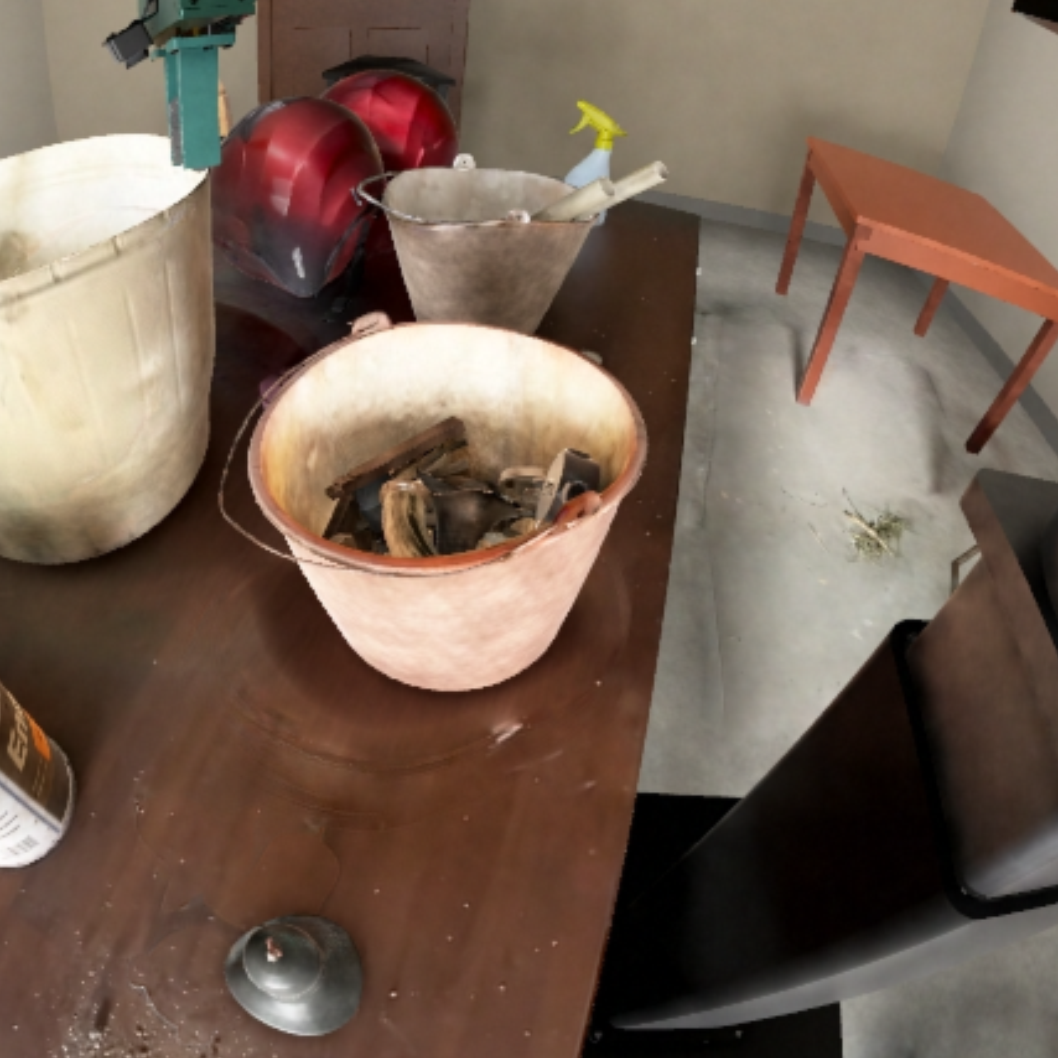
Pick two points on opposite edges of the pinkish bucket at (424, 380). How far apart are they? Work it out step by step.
True span: about 24.0 cm
Opposite edges: (261, 396), (589, 569)
Span in the image = sqrt((589 - 261)^2 + (569 - 396)^2) = 371 px
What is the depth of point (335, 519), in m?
0.483
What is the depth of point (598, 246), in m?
1.099
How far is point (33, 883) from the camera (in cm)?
32.3
